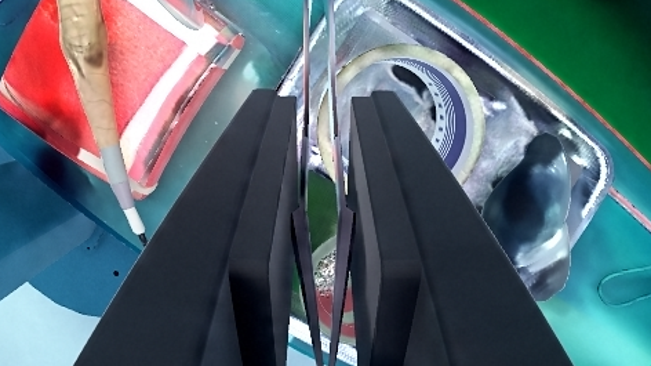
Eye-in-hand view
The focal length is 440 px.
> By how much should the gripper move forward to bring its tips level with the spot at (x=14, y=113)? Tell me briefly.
Around 188 mm forward.
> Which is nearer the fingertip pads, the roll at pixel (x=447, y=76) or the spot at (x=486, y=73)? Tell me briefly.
The roll at pixel (x=447, y=76) is the nearer one.
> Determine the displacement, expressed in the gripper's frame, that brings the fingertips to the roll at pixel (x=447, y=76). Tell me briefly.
Go 65 mm right, 28 mm down and 155 mm forward.
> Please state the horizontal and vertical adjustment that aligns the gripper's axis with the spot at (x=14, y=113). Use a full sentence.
It's 224 mm left and 58 mm down in the gripper's frame.
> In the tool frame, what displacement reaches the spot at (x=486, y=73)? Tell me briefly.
You'd move 110 mm right, 40 mm down and 212 mm forward.
